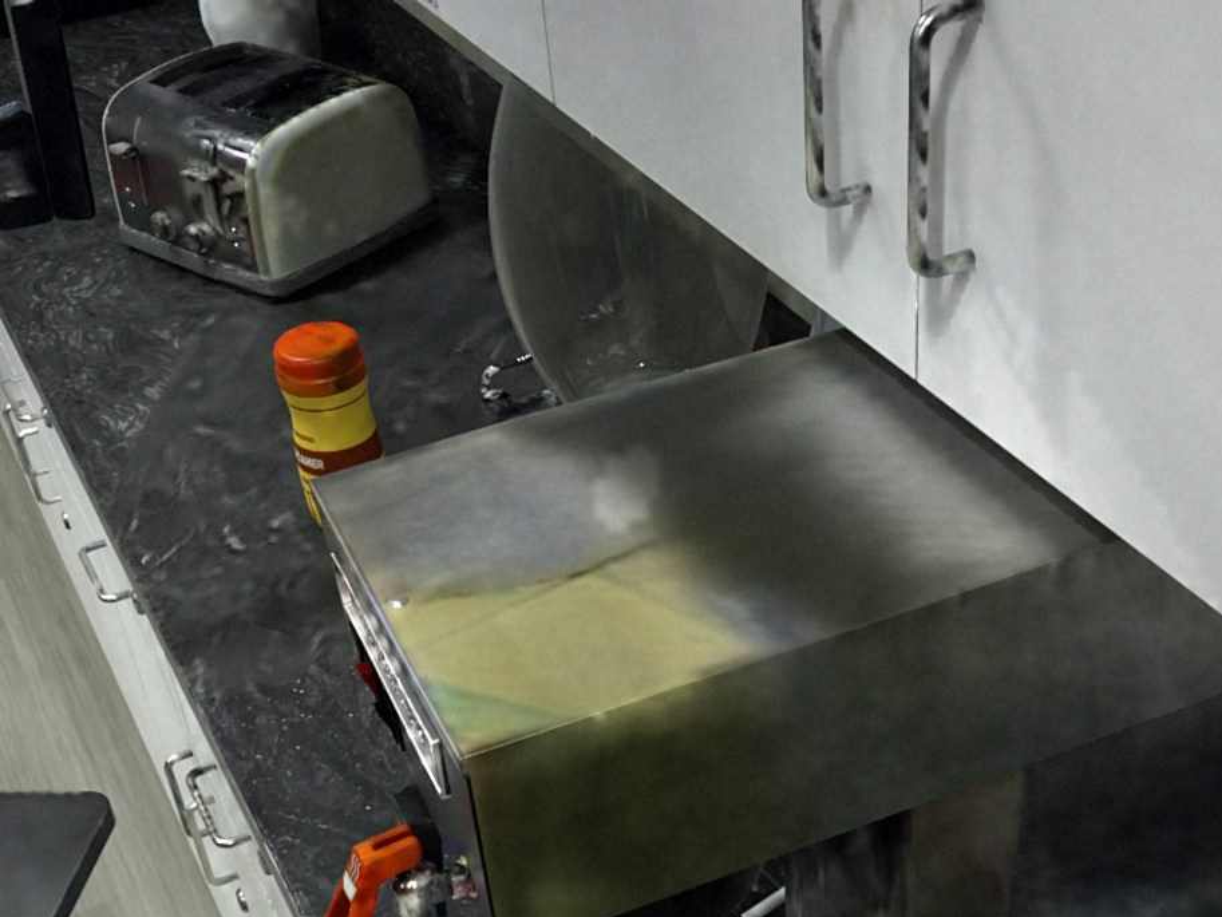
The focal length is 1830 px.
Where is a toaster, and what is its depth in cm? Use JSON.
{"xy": [303, 190], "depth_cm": 189.8}
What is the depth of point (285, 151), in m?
1.87
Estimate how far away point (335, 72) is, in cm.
197.4
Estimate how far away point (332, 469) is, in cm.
153.4
